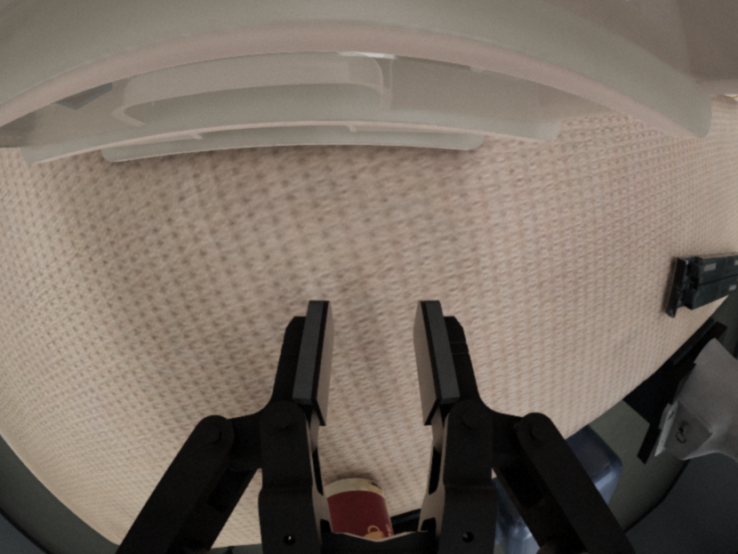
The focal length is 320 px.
**how much left or right till im lined up with the black folded laptop stand seen at (702, 285)**
right 377mm

**nearest to the jaws — point (353, 112) or point (358, 411)?**
point (353, 112)

**distance from fingertips to point (413, 245)?**
approximately 78mm

**Estimate how much forward motion is left before the fingertips draw level with the black folded laptop stand seen at (702, 285).**
approximately 83mm

